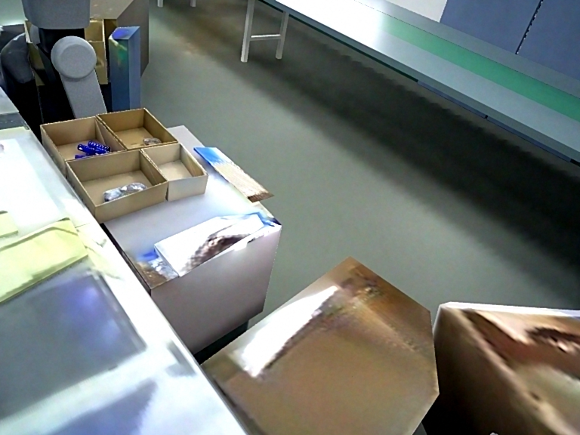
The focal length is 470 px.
### Is the parts box seen at column 128, row 131 less than 2 metres from the camera? True or false?
true

### Pick the nearer of the pale yellow strip seen at column 24, row 263 and the point at column 334, row 337. Use a full sentence.
Between the pale yellow strip seen at column 24, row 263 and the point at column 334, row 337, the one closer to the camera is the pale yellow strip seen at column 24, row 263.

### Can you tell if the point at column 65, row 68 is closer to the camera than the point at column 245, row 165? True or false?
true

